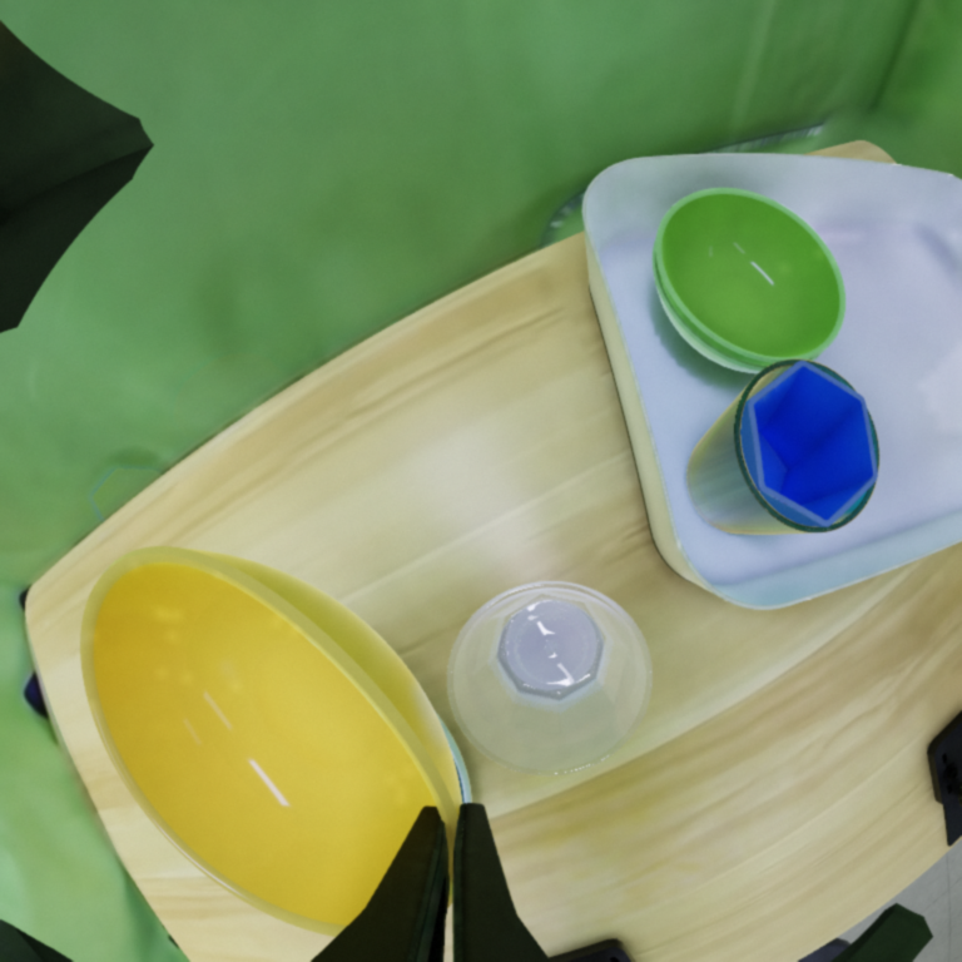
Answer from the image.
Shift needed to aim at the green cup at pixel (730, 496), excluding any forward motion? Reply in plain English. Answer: Aligning the claw with the green cup at pixel (730, 496) in the gripper's frame takes 4.5 inches right and 1.3 inches up.
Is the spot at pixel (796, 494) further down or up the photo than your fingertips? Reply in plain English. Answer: In the photo, the spot at pixel (796, 494) appears further up.
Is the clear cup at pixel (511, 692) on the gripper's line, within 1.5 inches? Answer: no
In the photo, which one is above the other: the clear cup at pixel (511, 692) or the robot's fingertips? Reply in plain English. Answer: In the photo, the clear cup at pixel (511, 692) is above the robot's fingertips.
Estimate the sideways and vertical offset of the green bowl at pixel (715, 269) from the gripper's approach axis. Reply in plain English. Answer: The in-plane displacement from the gripper axis to the green bowl at pixel (715, 269) amounts to 6.1 inches right and 6.0 inches up.
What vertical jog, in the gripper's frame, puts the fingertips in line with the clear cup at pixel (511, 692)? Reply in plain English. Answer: The gripper's vertical error to the clear cup at pixel (511, 692), expressed in its own frame, is 3.3 inches down.
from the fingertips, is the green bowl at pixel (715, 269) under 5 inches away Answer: no
